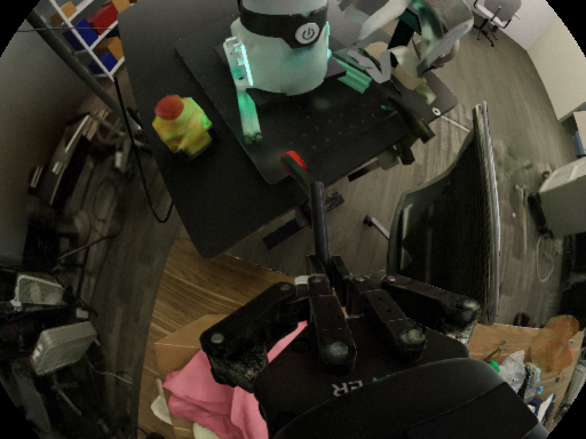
- the depth at the headset at x=449, y=18? Use cm.
- 18.8 centimetres
- How far off is the spot at pixel x=403, y=212 from the chair at x=449, y=224? Use cm.
- 25.5 centimetres
- distance from camera to the chair at x=449, y=224? Use cm.
- 56.9 centimetres
- Work out which of the spot at pixel x=406, y=326 and the stop button at x=189, y=119 is closer to the camera.
- The spot at pixel x=406, y=326
